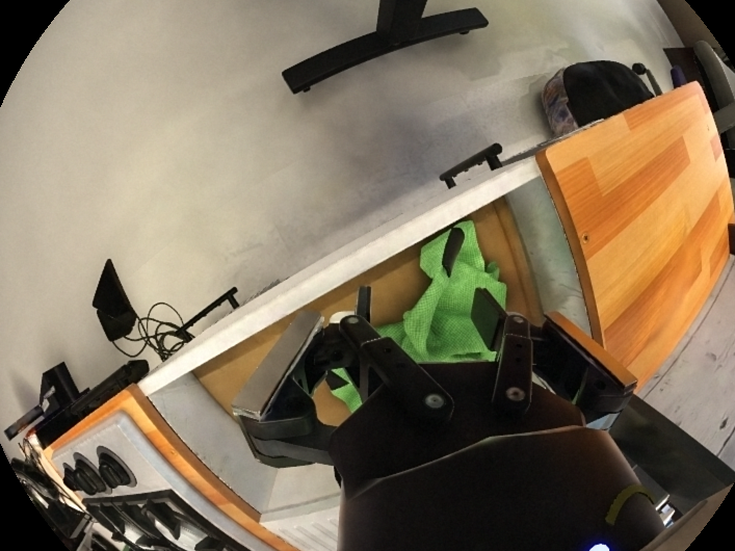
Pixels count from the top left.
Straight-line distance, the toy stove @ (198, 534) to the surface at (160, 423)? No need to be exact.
13 centimeters
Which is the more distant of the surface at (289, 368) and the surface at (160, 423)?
The surface at (160, 423)
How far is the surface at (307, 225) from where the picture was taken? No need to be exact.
69 centimeters
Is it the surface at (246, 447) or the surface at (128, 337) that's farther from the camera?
The surface at (128, 337)
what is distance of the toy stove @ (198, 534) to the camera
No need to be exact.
15 centimeters
